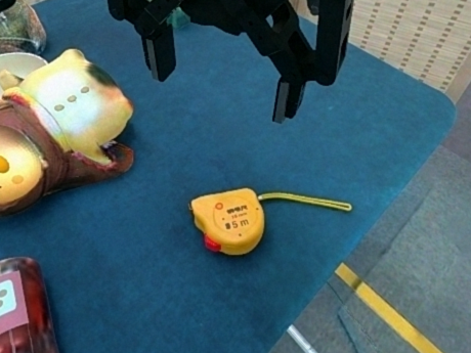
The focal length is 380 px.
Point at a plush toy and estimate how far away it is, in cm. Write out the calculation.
Location: (41, 122)
Edge pixels: (27, 76), (63, 191)
Size in pixels = sqrt((63 - 27)**2 + (191 - 76)**2) = 121 px
Actual size ~ 14.0 cm
Depth = focal length * actual size / size in pixels = 380 * 14.0 / 121 = 44.0 cm
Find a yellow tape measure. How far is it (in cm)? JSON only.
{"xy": [229, 210], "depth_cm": 42.5}
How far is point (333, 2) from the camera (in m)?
0.177
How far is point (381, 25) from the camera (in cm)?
97.5
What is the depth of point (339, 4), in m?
0.176
